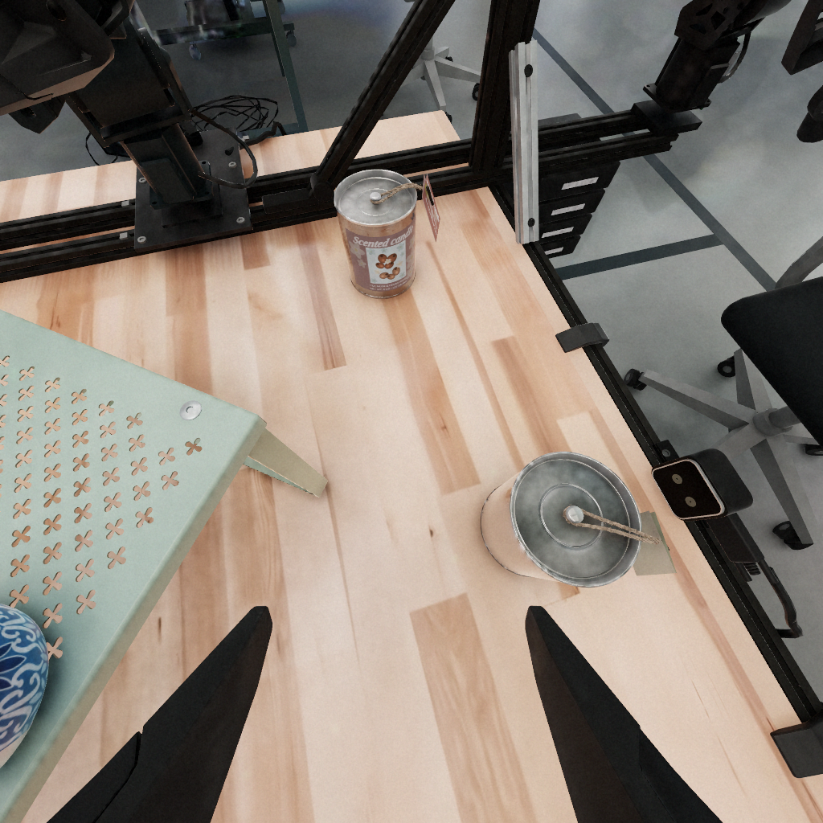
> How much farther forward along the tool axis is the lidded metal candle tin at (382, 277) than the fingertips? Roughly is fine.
about 30 cm
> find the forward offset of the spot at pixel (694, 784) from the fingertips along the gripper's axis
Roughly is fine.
about 3 cm
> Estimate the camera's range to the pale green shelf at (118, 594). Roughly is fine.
about 12 cm
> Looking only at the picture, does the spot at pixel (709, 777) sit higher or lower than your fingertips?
lower
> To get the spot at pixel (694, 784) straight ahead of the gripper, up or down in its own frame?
down
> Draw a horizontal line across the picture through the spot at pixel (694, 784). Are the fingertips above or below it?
above
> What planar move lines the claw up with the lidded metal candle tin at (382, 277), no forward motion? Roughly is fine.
2 cm to the left, then 9 cm up
